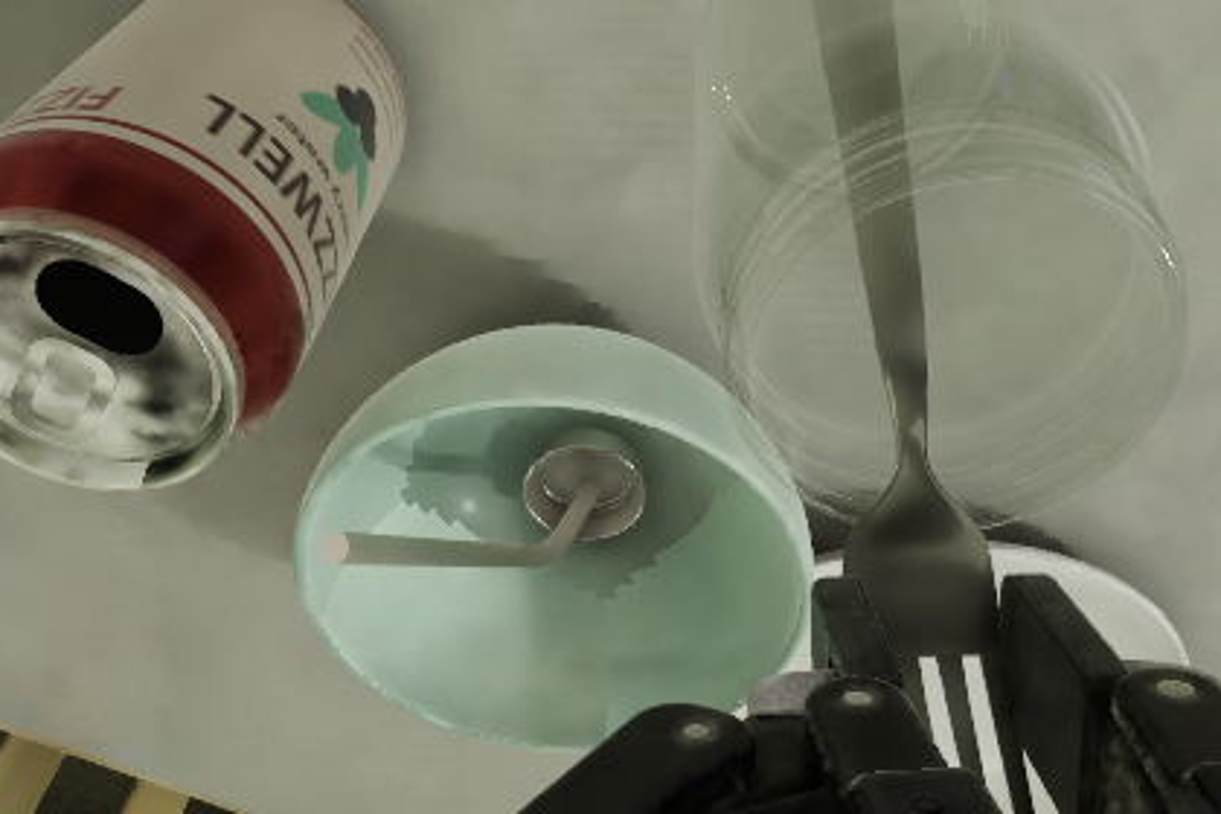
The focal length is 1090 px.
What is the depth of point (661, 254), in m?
0.30
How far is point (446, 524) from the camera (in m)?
0.35
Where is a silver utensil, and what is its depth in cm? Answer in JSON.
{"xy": [577, 466], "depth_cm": 34.5}
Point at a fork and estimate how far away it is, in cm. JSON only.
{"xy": [943, 603], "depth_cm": 16.9}
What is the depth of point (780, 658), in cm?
30.3
